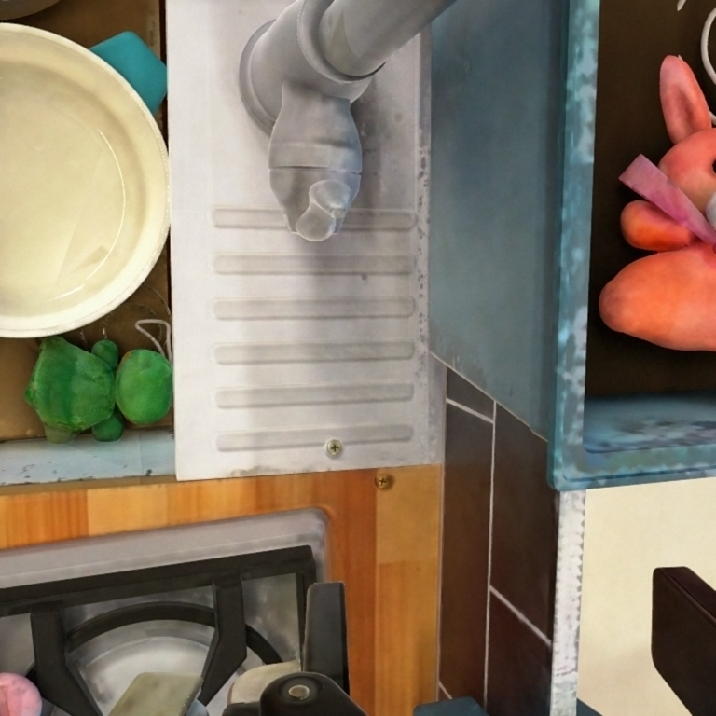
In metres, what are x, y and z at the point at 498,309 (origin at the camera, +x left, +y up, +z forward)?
(-0.040, 0.014, 0.222)

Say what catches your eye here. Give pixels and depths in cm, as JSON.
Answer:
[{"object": "green plush toy", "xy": [64, 391], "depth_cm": 36.2}, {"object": "gray faucet", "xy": [323, 136], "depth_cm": 26.0}]

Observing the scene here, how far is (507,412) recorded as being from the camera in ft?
0.952

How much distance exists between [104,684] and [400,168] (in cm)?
23.8

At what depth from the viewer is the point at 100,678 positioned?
0.997ft

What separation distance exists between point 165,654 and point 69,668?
0.038 m

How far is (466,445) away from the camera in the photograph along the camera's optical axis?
32.6 cm

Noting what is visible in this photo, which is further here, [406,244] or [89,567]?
[406,244]

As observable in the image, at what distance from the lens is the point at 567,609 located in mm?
263

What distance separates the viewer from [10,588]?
0.293 m

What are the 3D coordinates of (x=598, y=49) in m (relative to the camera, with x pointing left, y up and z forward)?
(-0.065, 0.083, 0.212)

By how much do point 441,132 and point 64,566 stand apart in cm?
21.3

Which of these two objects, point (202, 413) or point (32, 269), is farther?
point (32, 269)

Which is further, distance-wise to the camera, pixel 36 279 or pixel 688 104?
pixel 36 279

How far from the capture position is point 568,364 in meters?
0.177

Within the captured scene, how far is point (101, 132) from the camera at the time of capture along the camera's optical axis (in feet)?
1.247

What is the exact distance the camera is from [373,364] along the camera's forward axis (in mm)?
338

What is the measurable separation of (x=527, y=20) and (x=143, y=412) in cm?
26.1
